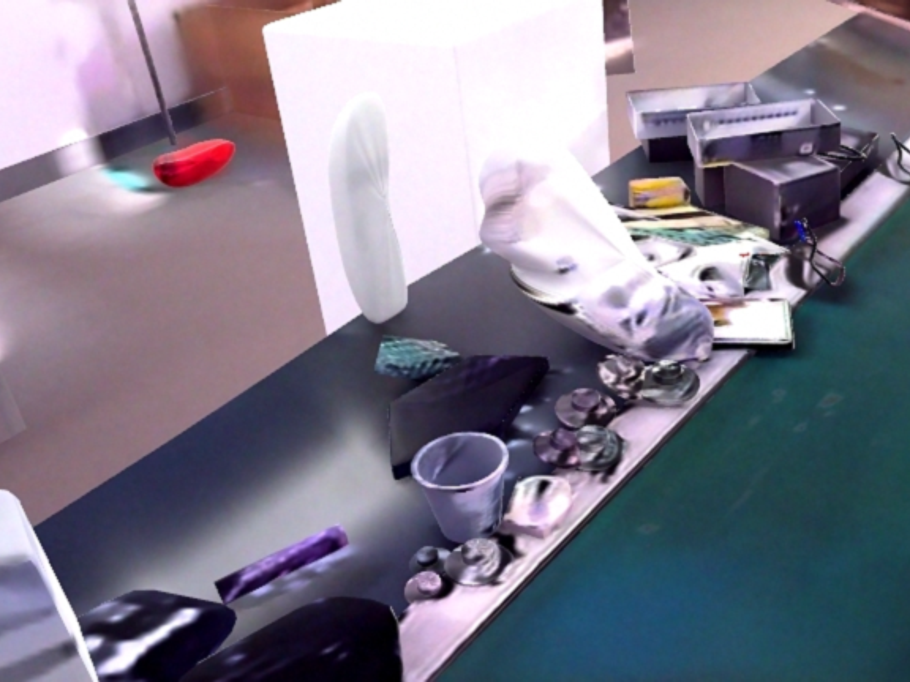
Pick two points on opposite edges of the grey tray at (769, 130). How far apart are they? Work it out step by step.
Real size ≈ 16.4 cm
Endpoints: (687, 141), (840, 122)
Size in the image = √((840 − 687)² + (141 − 122)²) = 154 px
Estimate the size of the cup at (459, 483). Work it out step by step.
Real size ≈ 7.7 cm
Endpoints: (459, 432), (459, 542)
Size in the image = 542 − 432 = 110 px
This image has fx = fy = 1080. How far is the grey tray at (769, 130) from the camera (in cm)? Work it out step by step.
Depth = focal length × real size / size in the image = 1080 × 16.4 / 154 = 115.0 cm
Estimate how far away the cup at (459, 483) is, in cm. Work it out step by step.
Depth = focal length × real size / size in the image = 1080 × 7.7 / 110 = 75.6 cm
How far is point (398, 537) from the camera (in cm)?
76.8
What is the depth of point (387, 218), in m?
1.016
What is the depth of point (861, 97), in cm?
152.3
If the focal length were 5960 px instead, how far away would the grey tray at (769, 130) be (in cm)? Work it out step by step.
Depth = focal length × real size / size in the image = 5960 × 16.4 / 154 = 634.7 cm
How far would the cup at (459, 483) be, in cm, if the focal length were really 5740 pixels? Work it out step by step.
Depth = focal length × real size / size in the image = 5740 × 7.7 / 110 = 401.8 cm
